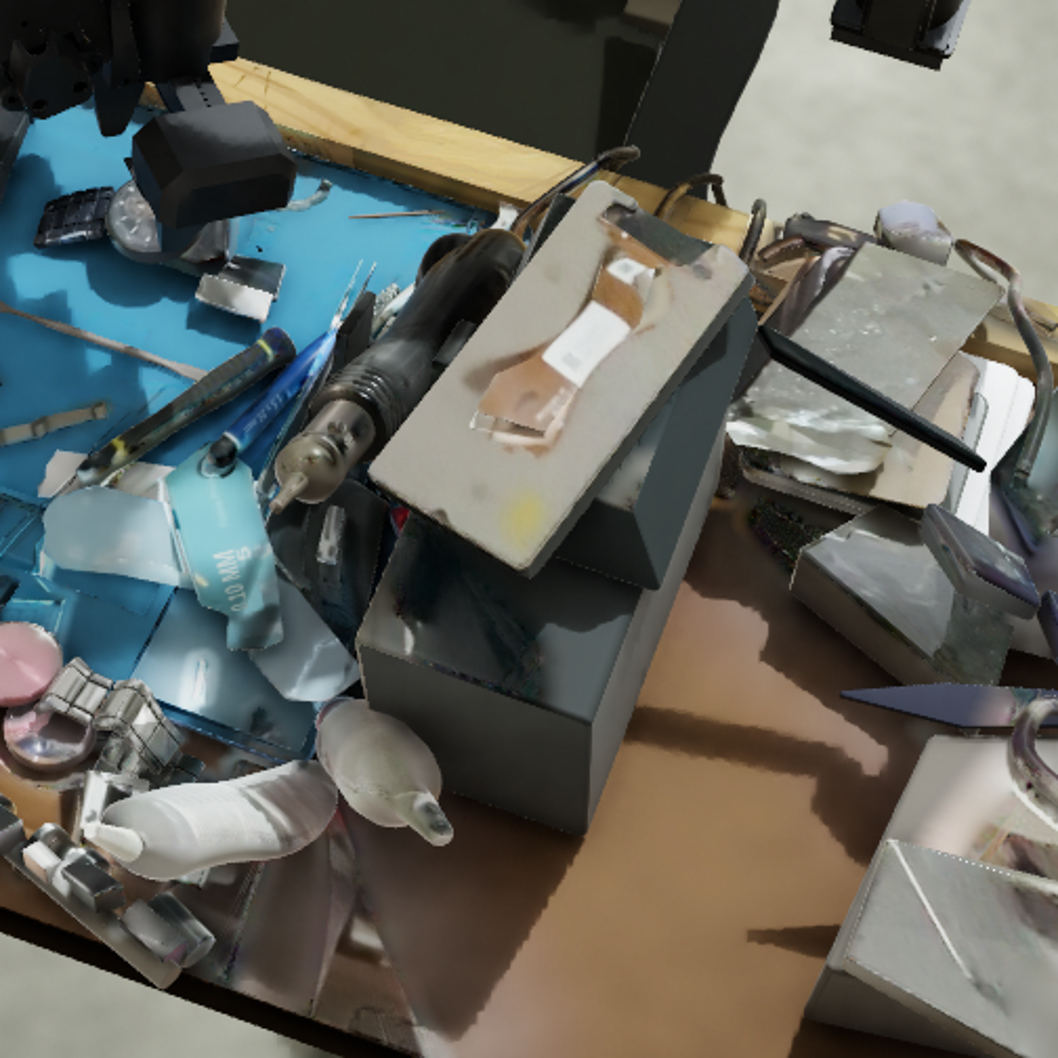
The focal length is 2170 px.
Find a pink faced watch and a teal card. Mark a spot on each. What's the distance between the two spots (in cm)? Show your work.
Pink faced watch: at (24, 660), depth ≈ 93.7 cm
Teal card: at (213, 536), depth ≈ 98.4 cm
Gap in the image plane ≈ 9.2 cm
Depth gap = 98.4 - 93.7 = 4.7 cm
Straight-line distance = √(gap in the image plane² + depth gap²) = √(9.2² + 4.7²) = 10.3 cm
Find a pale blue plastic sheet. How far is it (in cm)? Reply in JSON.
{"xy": [112, 530], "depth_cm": 99.2}
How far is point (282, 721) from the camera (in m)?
0.955
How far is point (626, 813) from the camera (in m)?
0.941
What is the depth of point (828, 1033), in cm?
88.6
